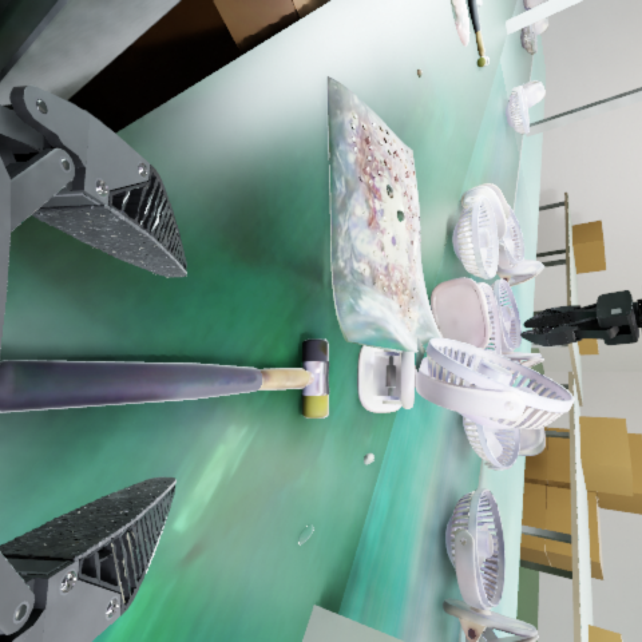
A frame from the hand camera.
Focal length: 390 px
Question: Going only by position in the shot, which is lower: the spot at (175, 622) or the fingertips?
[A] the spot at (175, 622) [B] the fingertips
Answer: A

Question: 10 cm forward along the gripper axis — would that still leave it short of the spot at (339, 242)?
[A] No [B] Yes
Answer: B

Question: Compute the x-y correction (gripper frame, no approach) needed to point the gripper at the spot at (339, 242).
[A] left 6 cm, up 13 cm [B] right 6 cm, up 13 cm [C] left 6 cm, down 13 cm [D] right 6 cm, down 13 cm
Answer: B

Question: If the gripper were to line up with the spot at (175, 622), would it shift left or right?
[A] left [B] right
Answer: A

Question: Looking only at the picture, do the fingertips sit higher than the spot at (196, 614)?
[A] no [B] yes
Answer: B

